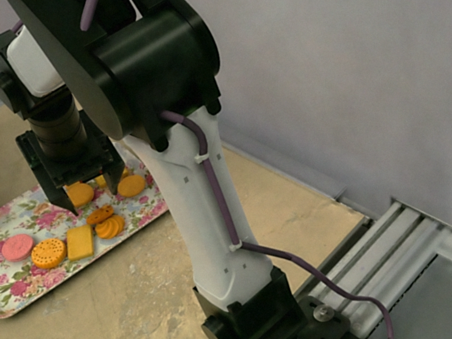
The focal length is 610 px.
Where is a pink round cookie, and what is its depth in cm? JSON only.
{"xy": [15, 253], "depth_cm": 86.8}
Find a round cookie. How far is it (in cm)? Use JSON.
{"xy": [44, 257], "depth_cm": 85.2}
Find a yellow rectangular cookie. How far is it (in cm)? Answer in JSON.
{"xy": [83, 247], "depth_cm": 85.7}
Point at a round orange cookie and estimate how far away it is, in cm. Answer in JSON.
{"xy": [131, 183], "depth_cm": 92.8}
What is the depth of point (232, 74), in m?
0.92
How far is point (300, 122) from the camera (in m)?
0.88
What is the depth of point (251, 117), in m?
0.96
